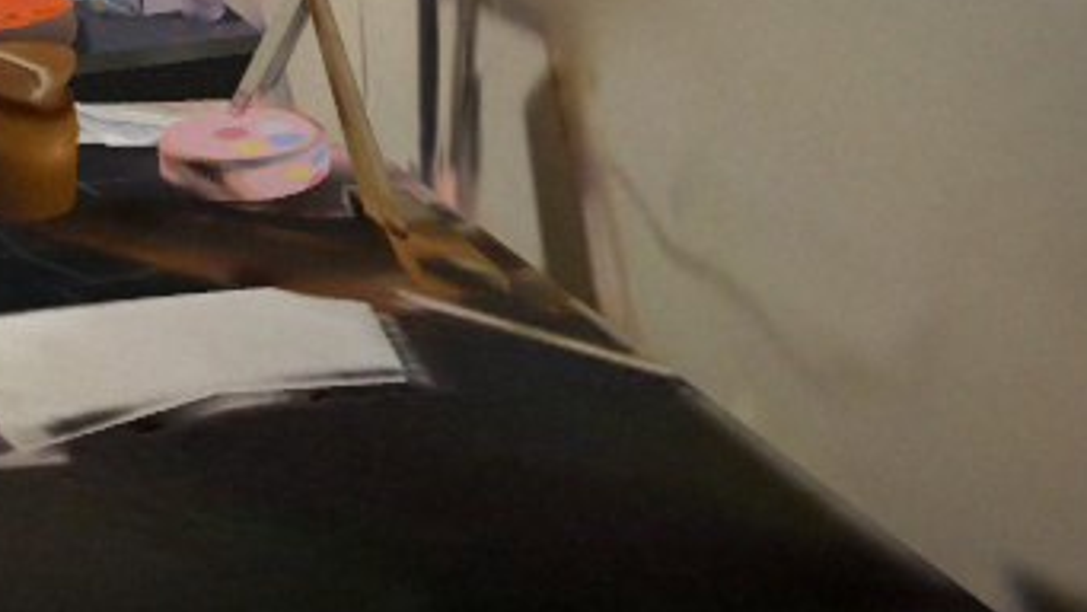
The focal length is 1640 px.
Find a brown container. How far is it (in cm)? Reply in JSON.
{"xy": [14, 119], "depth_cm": 108.2}
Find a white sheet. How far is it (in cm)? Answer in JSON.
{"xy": [27, 358], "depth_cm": 92.0}
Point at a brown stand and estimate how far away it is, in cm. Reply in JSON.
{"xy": [463, 269], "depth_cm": 100.1}
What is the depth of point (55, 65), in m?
1.080
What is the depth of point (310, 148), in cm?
115.9
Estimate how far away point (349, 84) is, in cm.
102.9
